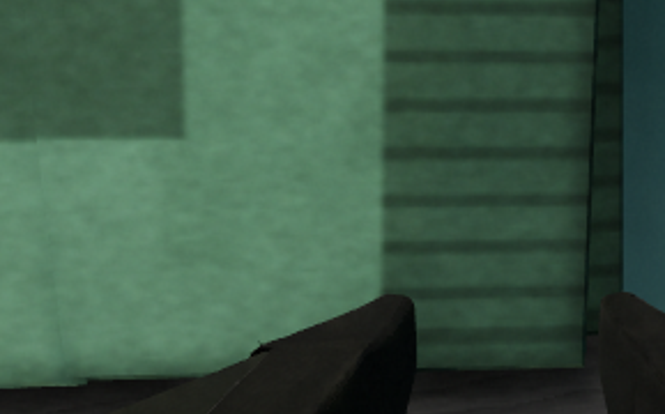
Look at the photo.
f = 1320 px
Q1. Give me the direct distance from the spot at pixel (233,72) to the spot at pixel (90,49). (Unit: inches) Just the number.
A1. 0.8

Q2. Give me the depth of the spot at pixel (90,49). (Unit: inches) Just the number.
A2. 7.4

Q3. Give an estimate of the distance between the spot at pixel (205,219) and the spot at pixel (452,392). (Unit: inches) Just the number.
A3. 2.0

